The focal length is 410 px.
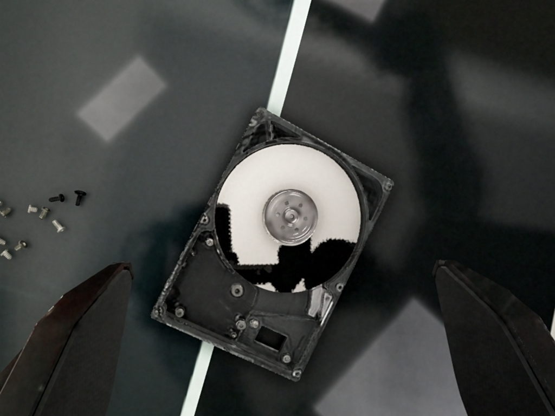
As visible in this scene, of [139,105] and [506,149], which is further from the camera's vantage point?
[506,149]

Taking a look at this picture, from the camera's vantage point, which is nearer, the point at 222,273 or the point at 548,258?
the point at 222,273

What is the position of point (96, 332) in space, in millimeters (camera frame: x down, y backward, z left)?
(27, -89, 39)

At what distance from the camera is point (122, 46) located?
0.170m

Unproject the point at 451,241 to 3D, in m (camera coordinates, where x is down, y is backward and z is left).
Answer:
(0.016, -0.199, -0.085)

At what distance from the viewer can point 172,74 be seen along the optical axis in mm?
174

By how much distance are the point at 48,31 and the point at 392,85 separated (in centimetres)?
15.0

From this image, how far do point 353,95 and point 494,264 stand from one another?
4.31 inches

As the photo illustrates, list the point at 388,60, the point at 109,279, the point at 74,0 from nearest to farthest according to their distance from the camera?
the point at 109,279 < the point at 74,0 < the point at 388,60

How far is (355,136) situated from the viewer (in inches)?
7.47

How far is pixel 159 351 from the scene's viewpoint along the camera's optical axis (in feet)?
0.573

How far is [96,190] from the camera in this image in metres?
0.169

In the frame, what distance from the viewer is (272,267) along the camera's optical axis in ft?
0.583

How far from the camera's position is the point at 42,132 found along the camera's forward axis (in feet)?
0.542

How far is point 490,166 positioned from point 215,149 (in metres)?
0.135

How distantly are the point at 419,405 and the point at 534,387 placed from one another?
14.5 centimetres

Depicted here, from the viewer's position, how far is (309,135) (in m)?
0.177
